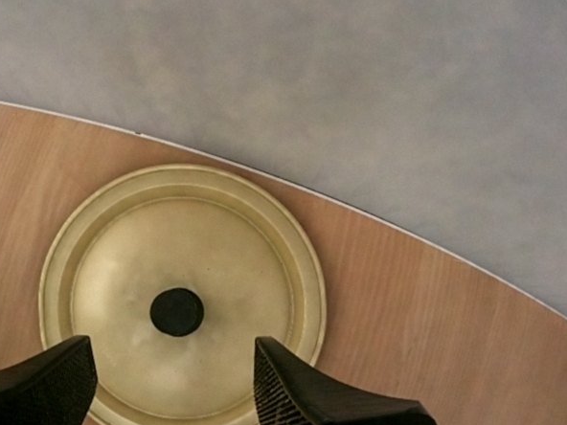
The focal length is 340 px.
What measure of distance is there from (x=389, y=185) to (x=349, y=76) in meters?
0.08

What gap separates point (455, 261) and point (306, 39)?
19.3 cm

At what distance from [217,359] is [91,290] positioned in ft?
0.27

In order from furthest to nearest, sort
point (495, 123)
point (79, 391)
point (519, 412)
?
point (519, 412), point (495, 123), point (79, 391)

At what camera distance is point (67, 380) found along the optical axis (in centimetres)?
7.6

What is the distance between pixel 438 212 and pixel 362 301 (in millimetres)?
71

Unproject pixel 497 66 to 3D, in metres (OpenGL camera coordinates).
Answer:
(0.065, 0.044, -0.084)

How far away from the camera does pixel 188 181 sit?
19.1 centimetres

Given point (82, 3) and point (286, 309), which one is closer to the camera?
point (82, 3)

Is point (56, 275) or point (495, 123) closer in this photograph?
point (495, 123)

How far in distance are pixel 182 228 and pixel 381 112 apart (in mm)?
121

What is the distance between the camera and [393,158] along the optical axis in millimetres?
154

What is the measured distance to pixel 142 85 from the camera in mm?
149

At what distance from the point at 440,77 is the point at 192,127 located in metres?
0.13

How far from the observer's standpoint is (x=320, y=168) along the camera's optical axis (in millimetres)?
189

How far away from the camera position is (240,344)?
0.18 metres

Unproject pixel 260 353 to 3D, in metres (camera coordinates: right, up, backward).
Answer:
(-0.006, -0.043, -0.100)

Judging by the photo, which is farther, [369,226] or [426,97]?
[369,226]

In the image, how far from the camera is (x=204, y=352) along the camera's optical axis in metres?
0.17

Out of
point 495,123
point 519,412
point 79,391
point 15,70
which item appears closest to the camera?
point 79,391

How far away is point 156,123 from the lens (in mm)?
185

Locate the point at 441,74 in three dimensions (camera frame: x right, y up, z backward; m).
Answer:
(0.051, 0.044, -0.097)

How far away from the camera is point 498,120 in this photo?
0.10 meters
